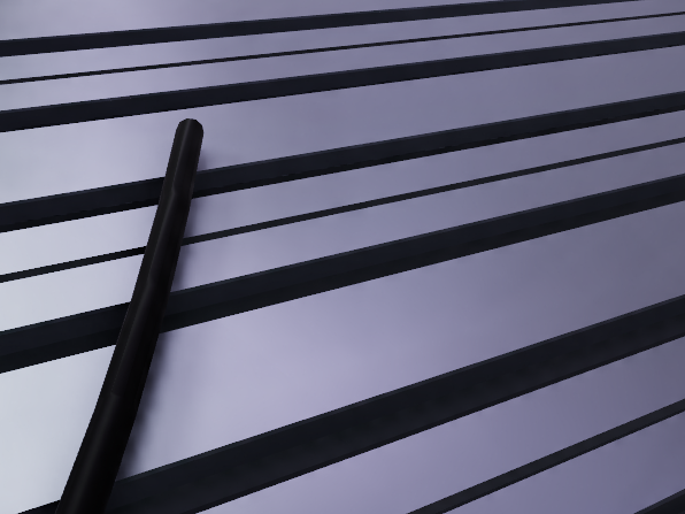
I'd like to know the distance between the spot at pixel (100, 420) and the spot at pixel (514, 1). (in centimetres) 29.6 cm
I'd like to know the distance between the spot at pixel (245, 463) and the spot at pixel (324, 137). (in centimetres) 12.1 cm
I'd like to know the distance between the spot at pixel (27, 20) and the spot at pixel (263, 232). (in centimetres) 12.7 cm
Give me the depth of the spot at pixel (324, 137). (in centimetres) 30.9 cm
Depth-wise, which is further back, the spot at pixel (245, 463) or the spot at pixel (27, 20)? The spot at pixel (27, 20)
depth of the spot at pixel (514, 1)
(in centimetres) 44.6 cm
